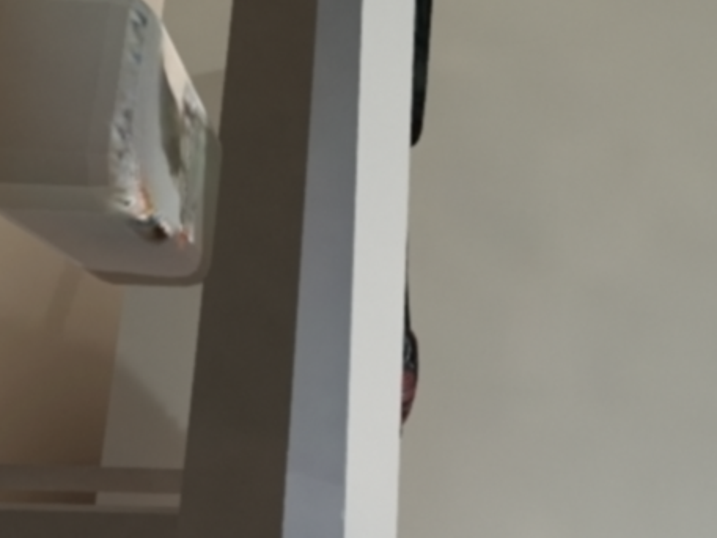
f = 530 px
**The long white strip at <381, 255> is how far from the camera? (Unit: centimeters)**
approx. 17.0 cm

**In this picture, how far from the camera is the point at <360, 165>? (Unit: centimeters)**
approx. 17.4 cm

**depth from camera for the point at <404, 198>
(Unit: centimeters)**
approx. 17.2 cm

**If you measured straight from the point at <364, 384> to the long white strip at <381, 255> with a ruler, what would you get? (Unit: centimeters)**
approx. 4.1 cm

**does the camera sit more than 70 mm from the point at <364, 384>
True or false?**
true

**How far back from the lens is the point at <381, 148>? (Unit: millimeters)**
approx. 175 mm

